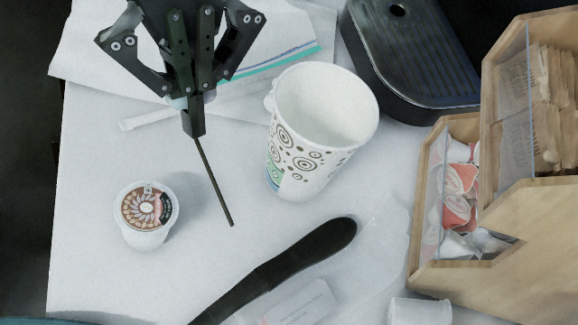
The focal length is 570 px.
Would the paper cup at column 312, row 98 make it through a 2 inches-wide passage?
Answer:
nope
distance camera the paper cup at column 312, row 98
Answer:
19.9 inches
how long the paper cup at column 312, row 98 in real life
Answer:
4.7 inches
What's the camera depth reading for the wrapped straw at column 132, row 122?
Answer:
20.9 inches
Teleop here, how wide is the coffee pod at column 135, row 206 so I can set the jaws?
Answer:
1.9 inches
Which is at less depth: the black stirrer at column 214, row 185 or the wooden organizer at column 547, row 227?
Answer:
the wooden organizer
